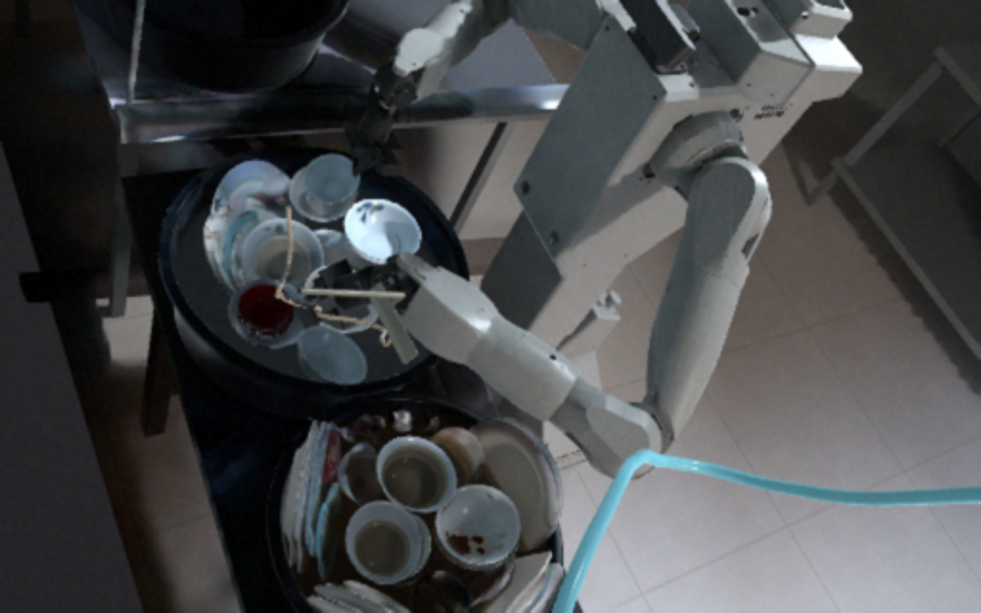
the stained white bowl at [474, 520] how wide
=> 0.14 m.
width of the small bowl at [330, 175]?
=> 0.10 m.
So which is further, the plate at [299, 456] or the pale blue bowl at [326, 372]?
=> The pale blue bowl.
